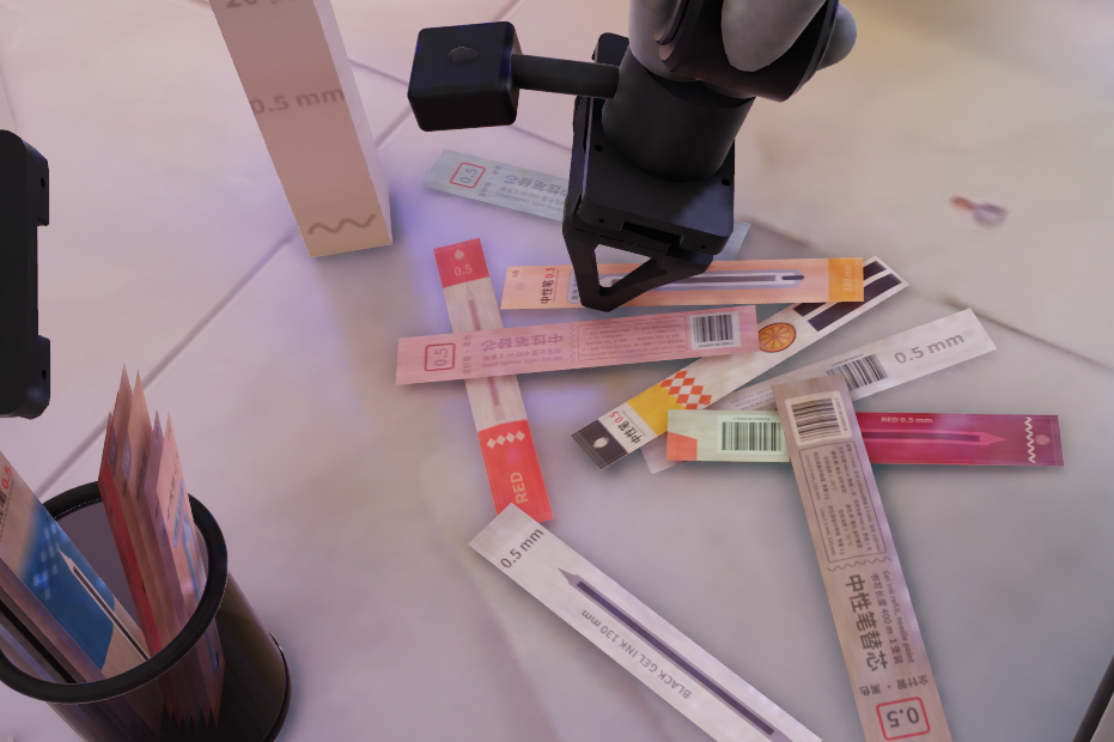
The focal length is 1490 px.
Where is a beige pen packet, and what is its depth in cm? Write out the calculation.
Pixel: (901, 715)
Edge pixels: (824, 586), (900, 565)
Size in pixels = √((900 - 824)² + (586 - 565)²) = 79 px
Physical size ≈ 3.4 cm
Distance from the camera = focal length × physical size / size in pixels = 1490 × 3.4 / 79 = 64.1 cm
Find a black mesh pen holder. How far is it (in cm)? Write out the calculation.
Pixel: (232, 681)
Edge pixels: (58, 714), (255, 612)
Size in pixels = √((255 - 58)² + (714 - 612)²) = 222 px
Physical size ≈ 7.9 cm
Distance from the camera = focal length × physical size / size in pixels = 1490 × 7.9 / 222 = 53.0 cm
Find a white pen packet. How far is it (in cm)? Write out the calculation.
Pixel: (566, 578)
Edge pixels: (624, 667), (663, 618)
Size in pixels = √((663 - 624)² + (667 - 618)²) = 63 px
Physical size ≈ 2.7 cm
Distance from the camera = focal length × physical size / size in pixels = 1490 × 2.7 / 63 = 63.9 cm
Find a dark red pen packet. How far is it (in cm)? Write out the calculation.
Pixel: (955, 446)
Edge pixels: (862, 437), (1061, 440)
Size in pixels = √((1061 - 862)² + (440 - 437)²) = 199 px
Physical size ≈ 8.8 cm
Distance from the camera = focal length × physical size / size in pixels = 1490 × 8.8 / 199 = 65.9 cm
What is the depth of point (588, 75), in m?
0.613
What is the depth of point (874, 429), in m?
0.665
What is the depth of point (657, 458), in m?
0.669
